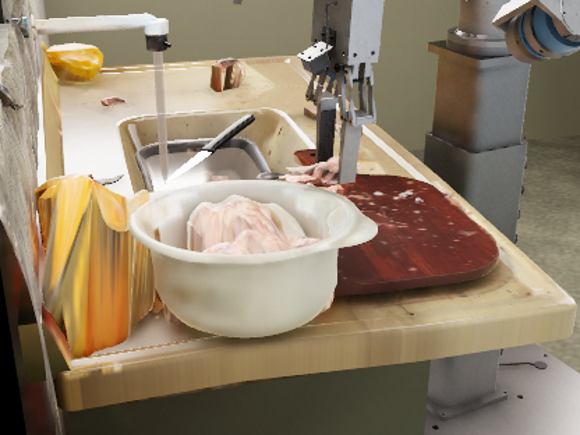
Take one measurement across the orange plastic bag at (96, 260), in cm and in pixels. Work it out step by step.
Real span ~ 18.6 cm
Opposite edges: (91, 178), (103, 348)
Apparent span = sqrt((103 - 91)**2 + (348 - 178)**2) = 170 px
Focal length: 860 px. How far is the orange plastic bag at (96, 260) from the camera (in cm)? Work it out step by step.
Depth = focal length * real span / apparent span = 860 * 18.6 / 170 = 94.1 cm
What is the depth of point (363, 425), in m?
1.148
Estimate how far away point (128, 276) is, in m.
0.949
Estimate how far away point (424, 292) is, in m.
1.041
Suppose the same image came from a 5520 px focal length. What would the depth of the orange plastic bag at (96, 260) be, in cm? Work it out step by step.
Depth = focal length * real span / apparent span = 5520 * 18.6 / 170 = 604.0 cm
